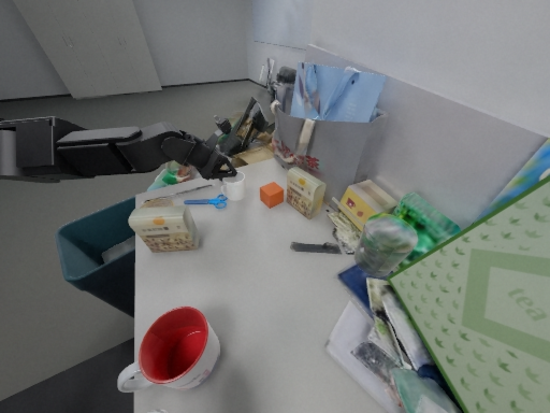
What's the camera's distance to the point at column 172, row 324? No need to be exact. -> 29 cm
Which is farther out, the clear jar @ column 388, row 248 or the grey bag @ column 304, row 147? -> the grey bag
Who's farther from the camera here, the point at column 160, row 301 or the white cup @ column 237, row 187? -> the white cup @ column 237, row 187
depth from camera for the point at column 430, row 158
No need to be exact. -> 40 cm
